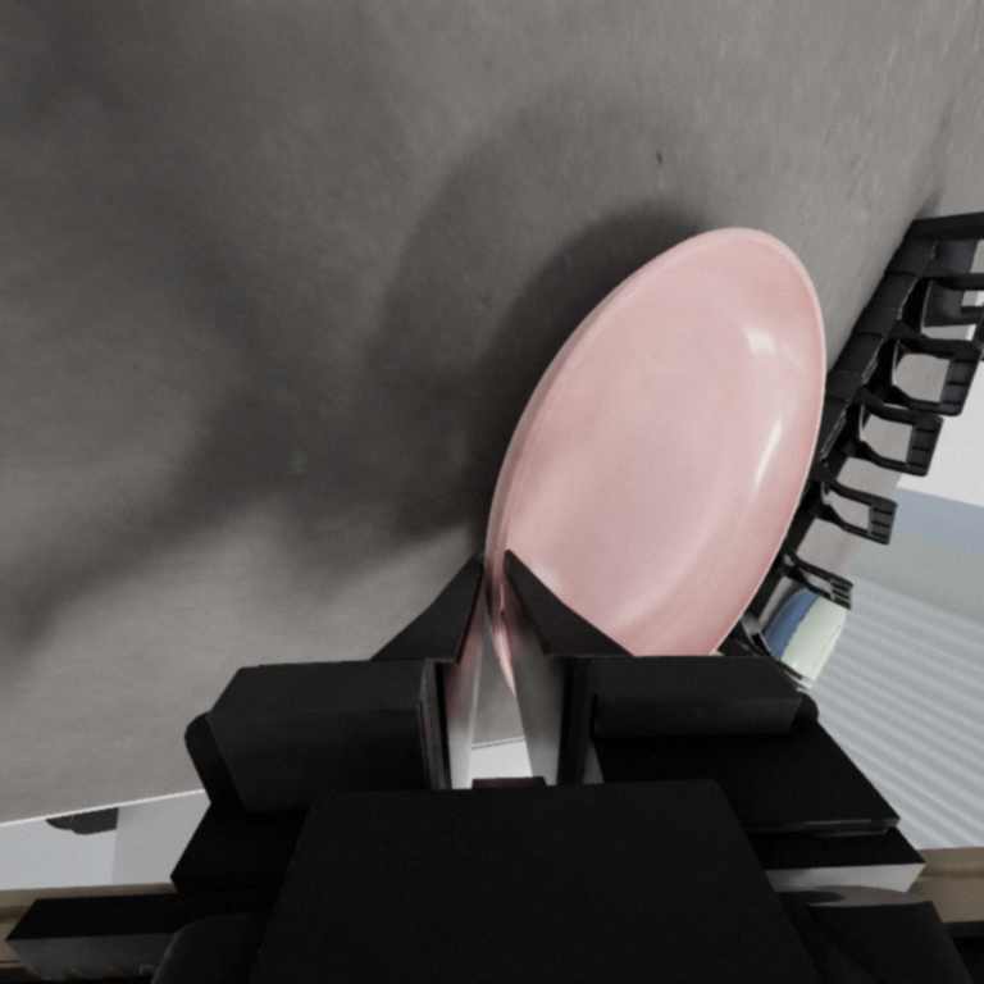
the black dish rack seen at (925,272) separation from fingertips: 448 millimeters
